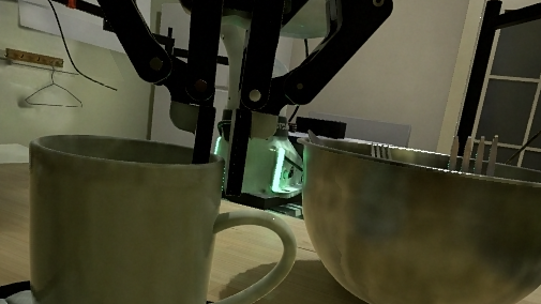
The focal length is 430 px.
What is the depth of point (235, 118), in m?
0.184
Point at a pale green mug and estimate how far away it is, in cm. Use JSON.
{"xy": [89, 198], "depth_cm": 15.4}
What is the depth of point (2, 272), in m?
0.294
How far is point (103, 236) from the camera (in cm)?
15.8
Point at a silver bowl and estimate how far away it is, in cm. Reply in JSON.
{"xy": [418, 266], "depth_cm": 26.1}
